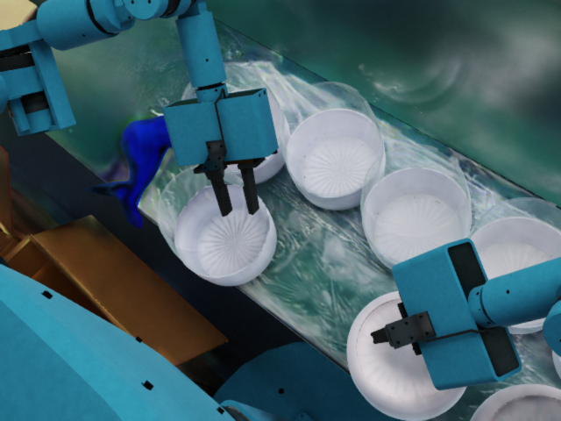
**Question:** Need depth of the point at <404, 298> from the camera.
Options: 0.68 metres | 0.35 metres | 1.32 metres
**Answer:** 0.68 metres

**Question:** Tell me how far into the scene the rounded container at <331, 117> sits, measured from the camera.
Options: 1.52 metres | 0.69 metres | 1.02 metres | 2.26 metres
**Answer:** 1.02 metres

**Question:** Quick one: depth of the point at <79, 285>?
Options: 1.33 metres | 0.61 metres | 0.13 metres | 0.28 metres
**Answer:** 1.33 metres

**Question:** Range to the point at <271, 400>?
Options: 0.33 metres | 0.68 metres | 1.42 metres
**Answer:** 1.42 metres

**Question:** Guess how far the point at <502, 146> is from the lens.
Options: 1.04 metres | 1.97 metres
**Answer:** 1.04 metres

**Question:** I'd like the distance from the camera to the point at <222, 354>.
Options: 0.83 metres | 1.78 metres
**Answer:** 1.78 metres

